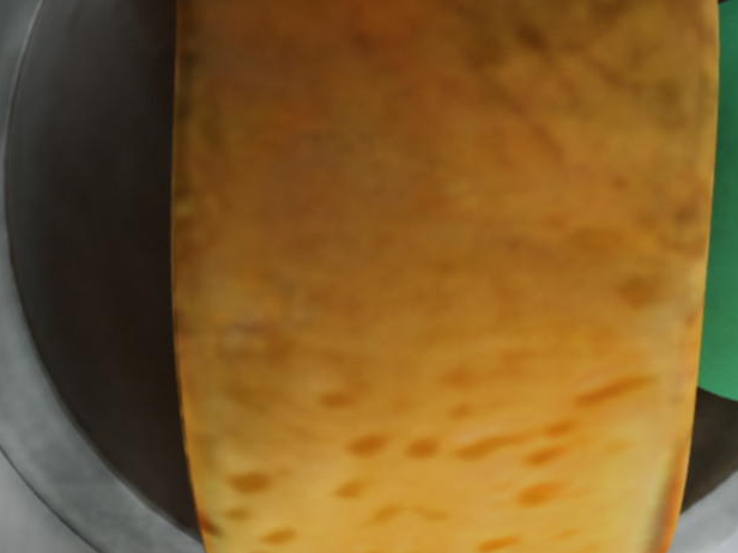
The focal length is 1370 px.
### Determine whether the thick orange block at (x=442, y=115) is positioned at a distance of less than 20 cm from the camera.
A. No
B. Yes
B

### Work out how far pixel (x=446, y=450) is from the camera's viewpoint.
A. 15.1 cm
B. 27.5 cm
A

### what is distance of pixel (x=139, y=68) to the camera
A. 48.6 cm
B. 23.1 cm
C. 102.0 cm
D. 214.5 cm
B

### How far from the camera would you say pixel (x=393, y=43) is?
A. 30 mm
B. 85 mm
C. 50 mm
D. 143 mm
D

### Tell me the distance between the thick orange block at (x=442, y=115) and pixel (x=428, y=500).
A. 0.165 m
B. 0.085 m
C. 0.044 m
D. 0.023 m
C

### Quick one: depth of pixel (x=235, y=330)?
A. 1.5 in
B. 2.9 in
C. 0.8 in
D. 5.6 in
D

